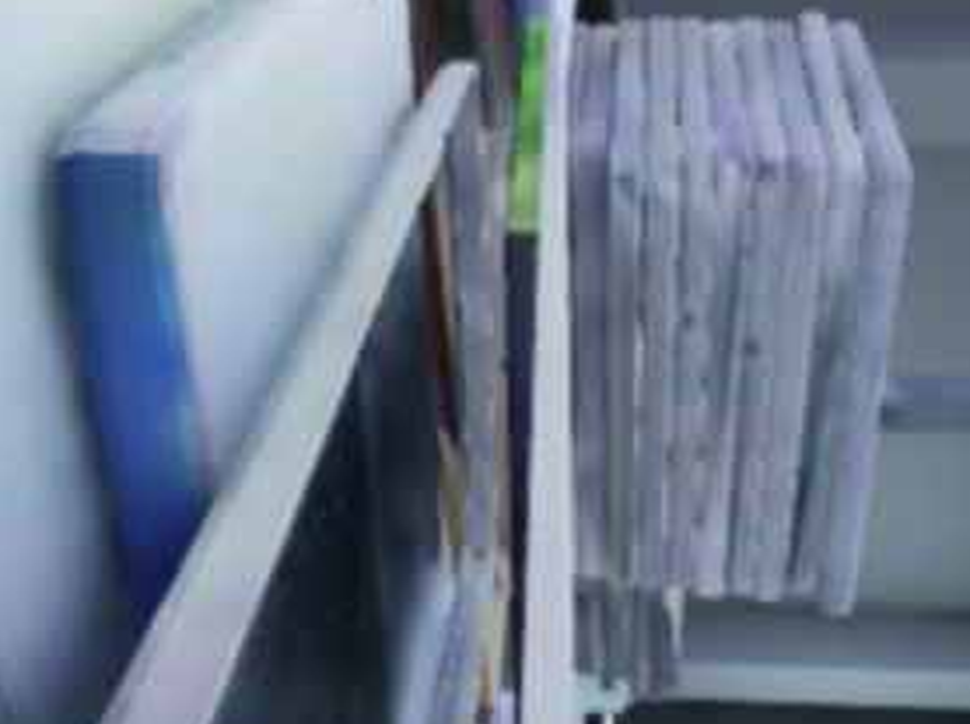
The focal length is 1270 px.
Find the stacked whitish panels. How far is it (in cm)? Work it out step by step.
Pixel: (747, 421)
Opposite edges: (753, 541), (760, 28)
Apparent size = √((760 - 753)² + (541 - 28)²) = 513 px
True size ≈ 24.3 cm
Distance = focal length · true size / apparent size = 1270 · 24.3 / 513 = 60.2 cm
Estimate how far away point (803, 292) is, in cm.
52.3
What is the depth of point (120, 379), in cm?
14.7
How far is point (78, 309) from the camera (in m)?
0.146
